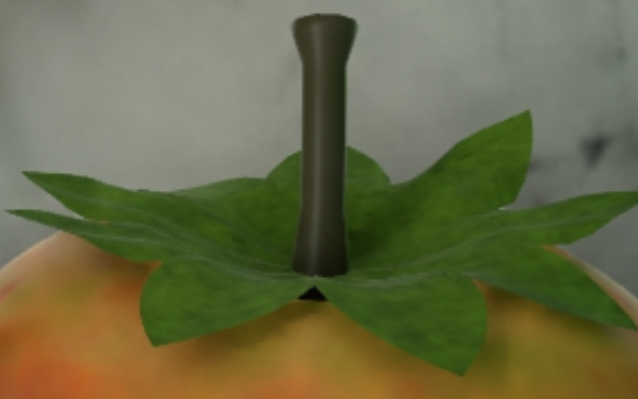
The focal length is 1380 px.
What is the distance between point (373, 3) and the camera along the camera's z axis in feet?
0.479

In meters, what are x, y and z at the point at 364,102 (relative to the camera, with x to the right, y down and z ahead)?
(0.005, -0.010, 0.146)

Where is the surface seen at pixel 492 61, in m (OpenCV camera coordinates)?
(0.018, -0.015, 0.147)

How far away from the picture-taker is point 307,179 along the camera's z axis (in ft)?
0.298

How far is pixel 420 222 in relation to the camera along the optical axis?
0.320ft

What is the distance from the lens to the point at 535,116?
14.8cm

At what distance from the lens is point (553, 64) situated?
0.485ft

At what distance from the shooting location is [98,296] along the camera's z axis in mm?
81

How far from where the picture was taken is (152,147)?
0.473ft

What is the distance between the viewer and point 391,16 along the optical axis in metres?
0.146

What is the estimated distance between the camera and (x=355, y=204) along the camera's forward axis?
101 mm

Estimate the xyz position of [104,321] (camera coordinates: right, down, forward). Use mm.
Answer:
(-12, 7, 79)
